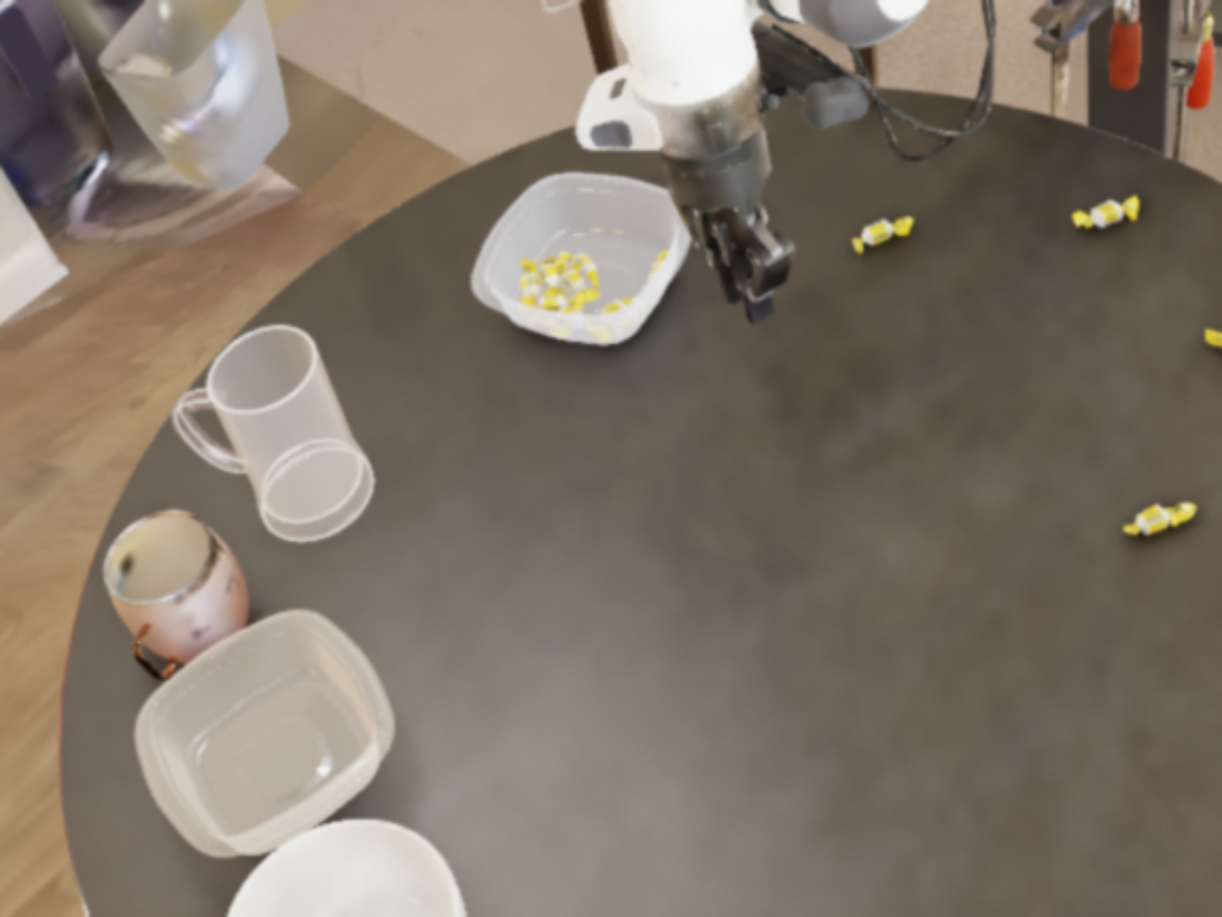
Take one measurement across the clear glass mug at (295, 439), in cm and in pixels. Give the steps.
Real size ≈ 17.1 cm
Opposite edges: (218, 358), (362, 509)
Size in pixels = √((362 − 218)² + (509 − 358)²) = 209 px
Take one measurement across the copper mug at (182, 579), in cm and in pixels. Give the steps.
Real size ≈ 9.4 cm
Opposite edges: (123, 619), (228, 549)
Size in pixels = √((228 − 123)² + (619 − 549)²) = 126 px
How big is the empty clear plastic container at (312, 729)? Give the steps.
Real size ≈ 17.8 cm
Opposite edges: (159, 805), (371, 664)
Size in pixels = √((371 − 159)² + (805 − 664)²) = 255 px
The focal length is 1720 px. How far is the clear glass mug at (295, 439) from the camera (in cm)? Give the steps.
Depth = focal length × real size / size in pixels = 1720 × 17.1 / 209 = 140.7 cm
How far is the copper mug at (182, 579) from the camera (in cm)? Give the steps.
Depth = focal length × real size / size in pixels = 1720 × 9.4 / 126 = 128.3 cm
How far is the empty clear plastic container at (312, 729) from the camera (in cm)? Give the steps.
Depth = focal length × real size / size in pixels = 1720 × 17.8 / 255 = 120.1 cm
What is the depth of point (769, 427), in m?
1.361
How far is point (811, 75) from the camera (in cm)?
119.8
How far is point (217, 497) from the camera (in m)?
1.460
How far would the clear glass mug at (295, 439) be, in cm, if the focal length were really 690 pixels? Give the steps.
Depth = focal length × real size / size in pixels = 690 × 17.1 / 209 = 56.5 cm
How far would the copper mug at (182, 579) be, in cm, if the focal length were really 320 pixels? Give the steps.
Depth = focal length × real size / size in pixels = 320 × 9.4 / 126 = 23.9 cm
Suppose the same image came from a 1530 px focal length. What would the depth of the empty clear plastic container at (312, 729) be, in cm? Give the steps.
Depth = focal length × real size / size in pixels = 1530 × 17.8 / 255 = 106.8 cm
